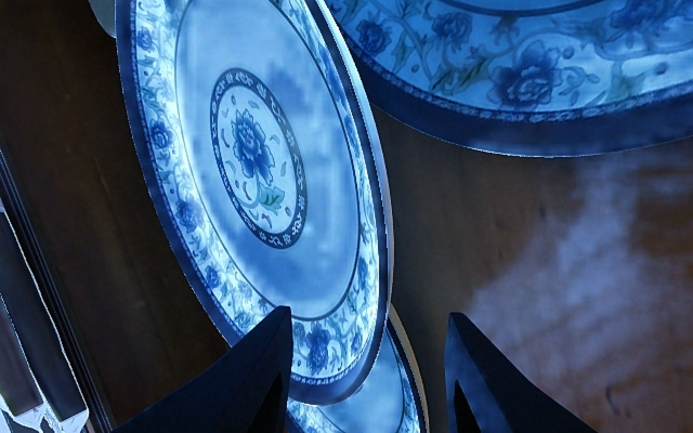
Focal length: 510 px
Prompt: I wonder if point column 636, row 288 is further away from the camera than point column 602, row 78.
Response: yes

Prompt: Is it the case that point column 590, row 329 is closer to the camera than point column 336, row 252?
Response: yes

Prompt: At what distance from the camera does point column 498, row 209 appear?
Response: 0.139 meters

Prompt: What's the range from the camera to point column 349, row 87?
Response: 0.108 meters

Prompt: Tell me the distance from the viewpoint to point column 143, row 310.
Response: 0.326 meters

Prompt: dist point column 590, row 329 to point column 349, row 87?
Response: 0.085 meters

